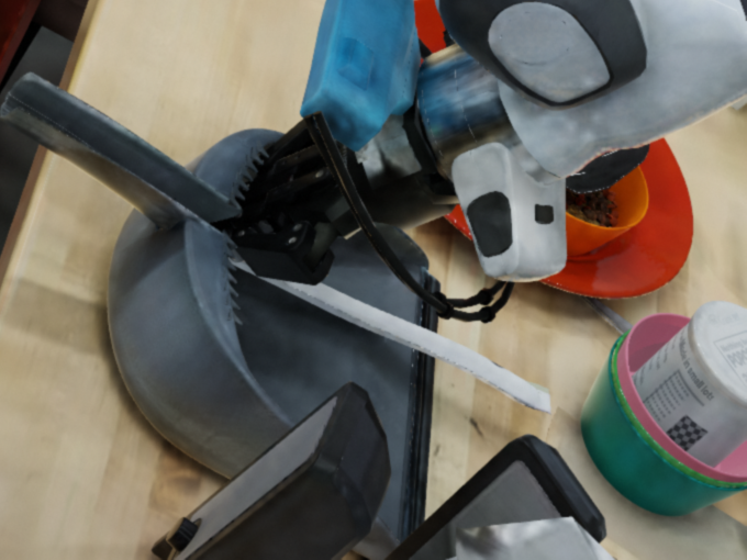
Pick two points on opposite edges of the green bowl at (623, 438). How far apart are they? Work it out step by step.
Actual size ~ 9.9 cm
Opposite edges: (597, 376), (697, 509)
Size in the image = sqrt((697 - 597)**2 + (509 - 376)**2) = 166 px
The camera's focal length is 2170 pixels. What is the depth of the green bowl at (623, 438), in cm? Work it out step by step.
Distance from the camera = focal length * actual size / size in the image = 2170 * 9.9 / 166 = 129.4 cm
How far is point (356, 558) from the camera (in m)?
1.167
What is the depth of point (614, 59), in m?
1.024
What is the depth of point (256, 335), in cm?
122.5
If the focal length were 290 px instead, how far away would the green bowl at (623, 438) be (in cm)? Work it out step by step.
Distance from the camera = focal length * actual size / size in the image = 290 * 9.9 / 166 = 17.3 cm
